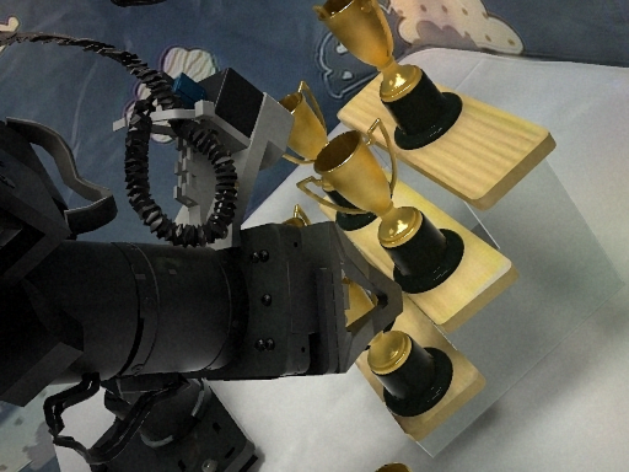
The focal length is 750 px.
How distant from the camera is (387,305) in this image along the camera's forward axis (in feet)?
1.26

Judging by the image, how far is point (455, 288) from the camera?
42.1 cm

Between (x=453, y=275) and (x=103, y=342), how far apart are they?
8.51 inches

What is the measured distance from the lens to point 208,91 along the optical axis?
364 millimetres

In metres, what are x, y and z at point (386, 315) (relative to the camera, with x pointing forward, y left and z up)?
(0.381, -0.036, -0.040)

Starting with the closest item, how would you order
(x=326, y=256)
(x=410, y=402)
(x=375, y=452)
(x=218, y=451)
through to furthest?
(x=326, y=256), (x=410, y=402), (x=375, y=452), (x=218, y=451)

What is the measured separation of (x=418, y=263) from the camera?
0.43m

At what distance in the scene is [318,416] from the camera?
57.3 centimetres

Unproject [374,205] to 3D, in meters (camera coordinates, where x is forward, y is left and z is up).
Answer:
(0.412, -0.033, 0.016)

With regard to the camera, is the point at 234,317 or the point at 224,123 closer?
the point at 234,317

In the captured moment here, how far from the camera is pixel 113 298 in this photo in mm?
284

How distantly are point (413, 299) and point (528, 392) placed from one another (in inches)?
4.04

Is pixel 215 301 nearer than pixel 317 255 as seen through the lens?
Yes

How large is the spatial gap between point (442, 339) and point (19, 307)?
282mm

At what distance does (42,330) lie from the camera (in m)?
0.24

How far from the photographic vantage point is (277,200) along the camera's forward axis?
853 mm

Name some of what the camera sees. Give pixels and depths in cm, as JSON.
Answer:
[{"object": "gold trophy", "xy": [344, 167], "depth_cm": 39.2}]

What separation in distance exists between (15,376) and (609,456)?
1.030 ft
